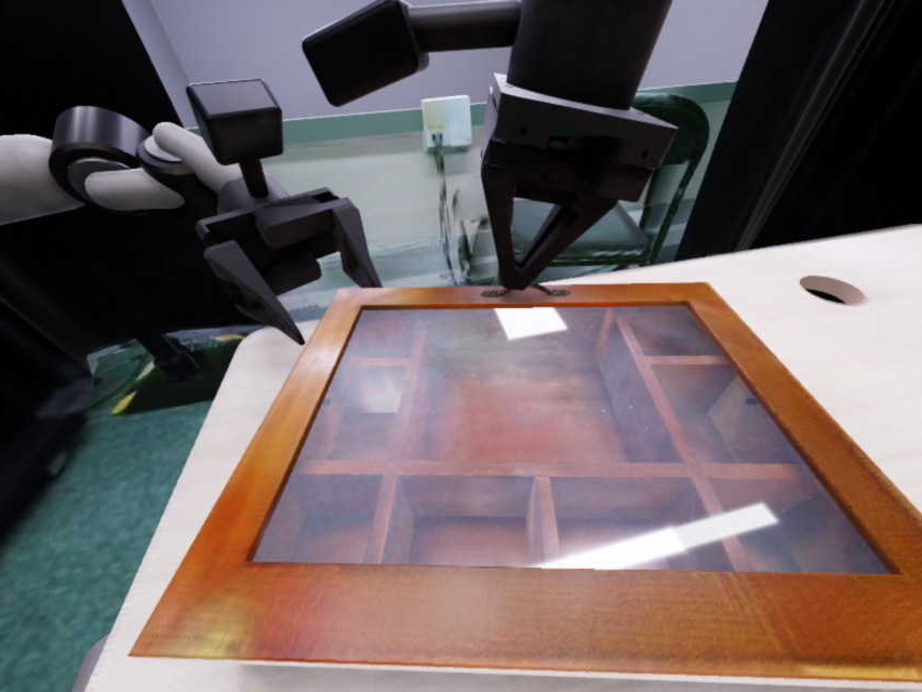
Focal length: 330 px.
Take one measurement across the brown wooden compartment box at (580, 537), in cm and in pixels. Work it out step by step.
Physical size ≈ 18.9 cm
Edge pixels: (575, 676), (590, 284)
Apparent size = √((590 − 575)² + (676 − 284)²) = 392 px
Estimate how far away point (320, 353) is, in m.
0.186
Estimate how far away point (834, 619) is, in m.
0.095
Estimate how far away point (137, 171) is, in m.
0.258
